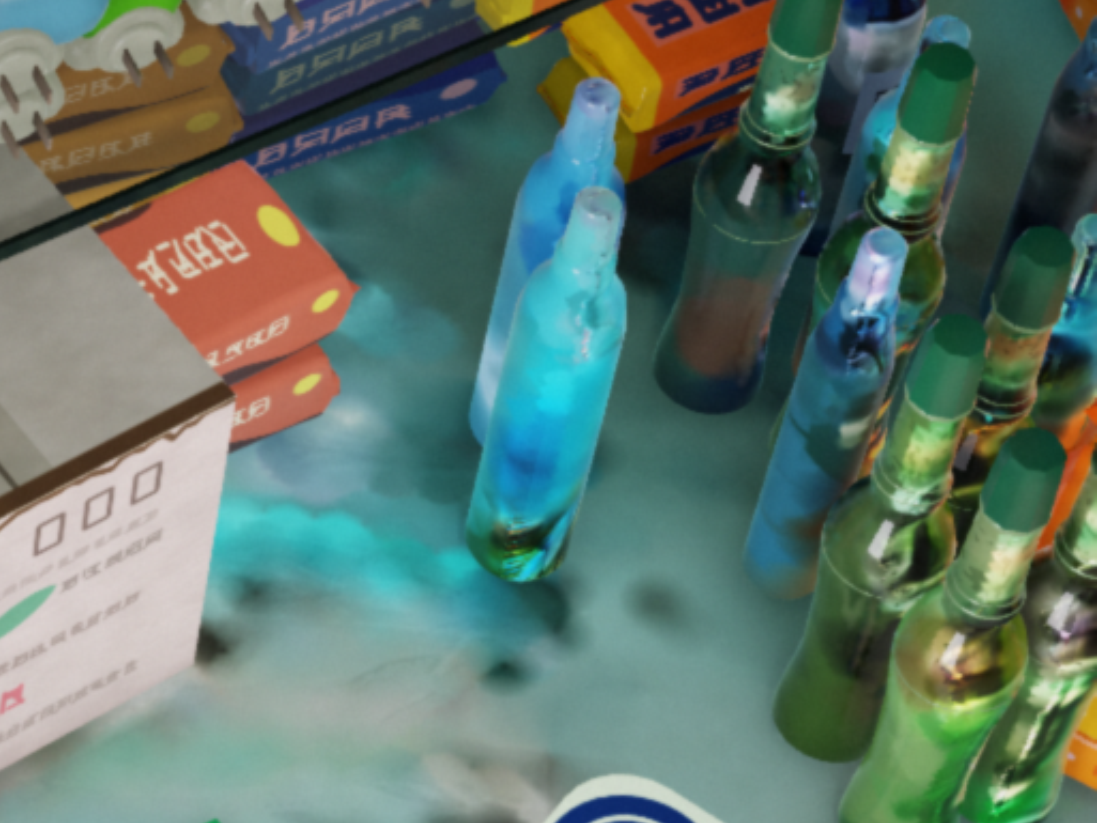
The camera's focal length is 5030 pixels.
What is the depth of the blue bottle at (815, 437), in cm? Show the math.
True size ≈ 3.4 cm
Endpoints: (780, 427), (866, 453)
Size in the image = √((866 - 780)² + (453 - 427)²) = 90 px
Depth = focal length · true size / size in the image = 5030 · 3.4 / 90 = 190.0 cm
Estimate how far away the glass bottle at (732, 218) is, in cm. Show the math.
True size ≈ 4.5 cm
Endpoints: (692, 205), (803, 241)
Size in the image = √((803 - 692)² + (241 - 205)²) = 117 px
Depth = focal length · true size / size in the image = 5030 · 4.5 / 117 = 193.5 cm
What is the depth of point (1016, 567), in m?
1.774
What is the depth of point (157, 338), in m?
1.817
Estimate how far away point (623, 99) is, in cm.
206.8
